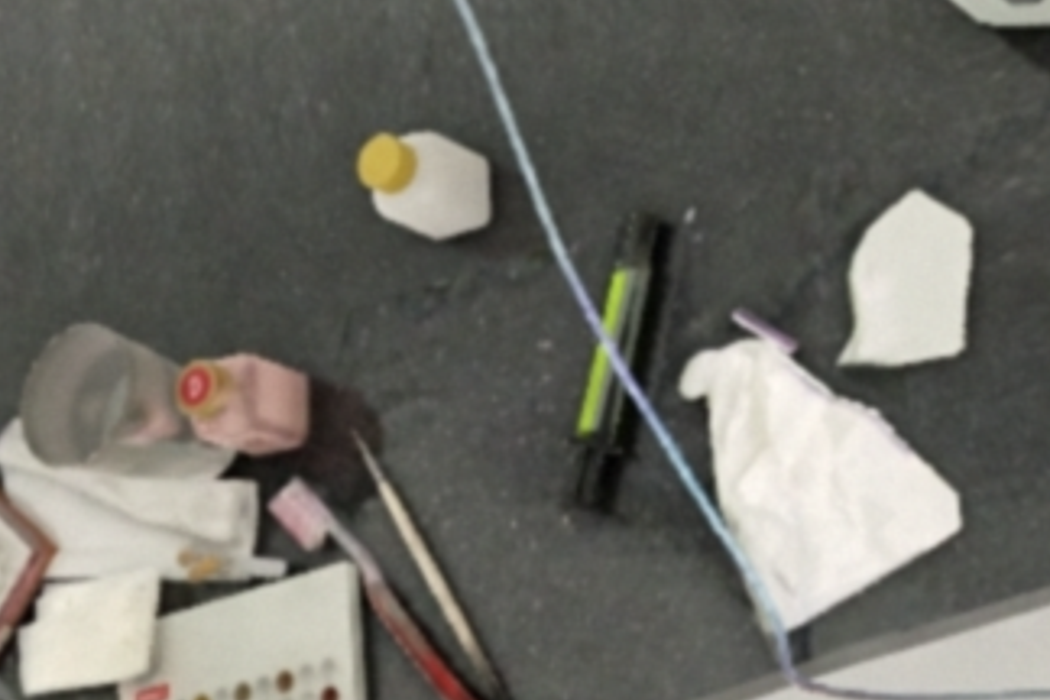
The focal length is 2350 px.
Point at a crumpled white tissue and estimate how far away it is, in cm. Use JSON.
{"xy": [834, 529], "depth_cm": 100.1}
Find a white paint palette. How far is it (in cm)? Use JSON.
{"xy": [273, 656], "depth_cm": 114.6}
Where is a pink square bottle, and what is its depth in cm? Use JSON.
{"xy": [270, 393], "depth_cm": 116.3}
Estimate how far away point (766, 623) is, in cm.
100.7
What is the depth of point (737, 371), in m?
1.048
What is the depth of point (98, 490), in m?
1.234
